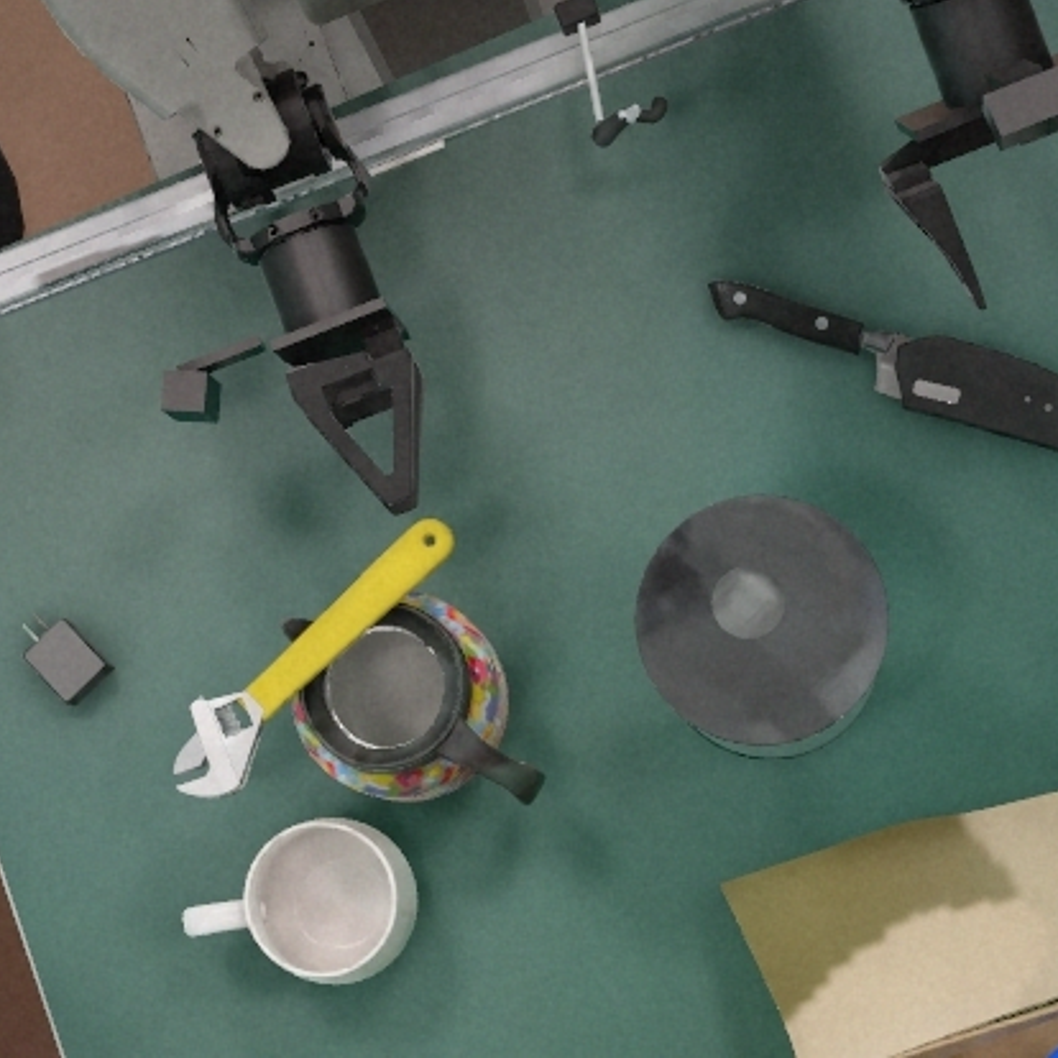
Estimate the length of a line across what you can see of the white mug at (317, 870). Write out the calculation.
Actual size ~ 8.8 cm
Edge pixels: (281, 967), (337, 817)
Size in pixels = sqrt((337 - 281)**2 + (967 - 817)**2) = 160 px
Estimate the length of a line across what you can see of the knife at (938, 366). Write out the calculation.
Actual size ~ 4.7 cm
Edge pixels: (925, 415), (946, 337)
Size in pixels = sqrt((946 - 925)**2 + (415 - 337)**2) = 81 px
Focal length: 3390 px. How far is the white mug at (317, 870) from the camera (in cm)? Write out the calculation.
Depth = focal length * actual size / size in pixels = 3390 * 8.8 / 160 = 186.5 cm
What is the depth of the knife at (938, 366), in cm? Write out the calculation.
Depth = focal length * actual size / size in pixels = 3390 * 4.7 / 81 = 196.7 cm
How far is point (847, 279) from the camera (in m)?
1.955
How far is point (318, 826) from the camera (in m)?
1.876
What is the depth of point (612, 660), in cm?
194.8
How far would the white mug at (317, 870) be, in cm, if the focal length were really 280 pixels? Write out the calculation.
Depth = focal length * actual size / size in pixels = 280 * 8.8 / 160 = 15.4 cm
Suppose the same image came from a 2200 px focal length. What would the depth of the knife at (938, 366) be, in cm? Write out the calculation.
Depth = focal length * actual size / size in pixels = 2200 * 4.7 / 81 = 127.7 cm
